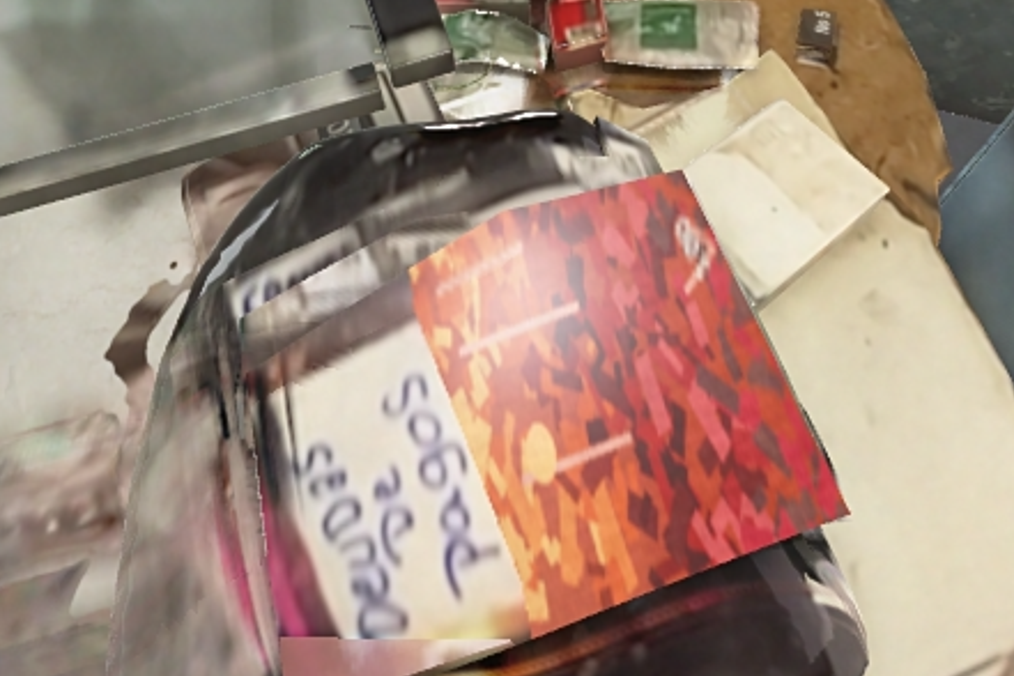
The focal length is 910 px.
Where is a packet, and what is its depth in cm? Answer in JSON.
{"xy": [693, 31], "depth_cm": 56.3}
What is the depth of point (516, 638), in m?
0.365
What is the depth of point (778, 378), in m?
0.383
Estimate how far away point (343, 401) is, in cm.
37.9
